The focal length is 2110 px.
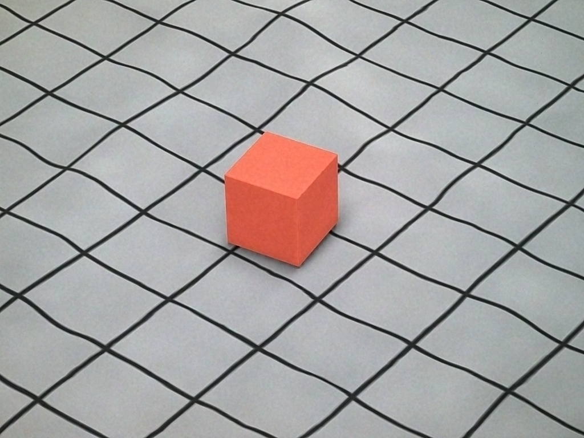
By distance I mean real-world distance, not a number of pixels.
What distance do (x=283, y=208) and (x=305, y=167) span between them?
0.85 inches

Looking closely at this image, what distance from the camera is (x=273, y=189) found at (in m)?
0.88

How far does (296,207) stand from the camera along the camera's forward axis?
874 millimetres

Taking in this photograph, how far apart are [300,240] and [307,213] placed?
0.01 metres

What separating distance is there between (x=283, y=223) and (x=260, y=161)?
29 mm

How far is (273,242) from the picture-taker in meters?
0.89

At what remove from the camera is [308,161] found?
89.0 cm

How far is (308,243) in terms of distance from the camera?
895 millimetres

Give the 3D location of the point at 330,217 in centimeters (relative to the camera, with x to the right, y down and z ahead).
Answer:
(1.7, -0.1, 90.8)

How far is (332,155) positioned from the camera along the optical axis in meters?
0.89

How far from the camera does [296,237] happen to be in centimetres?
88.4

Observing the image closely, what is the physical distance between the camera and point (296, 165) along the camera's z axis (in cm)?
88.8

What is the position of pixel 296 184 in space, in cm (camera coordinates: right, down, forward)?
(0.2, -1.4, 87.8)
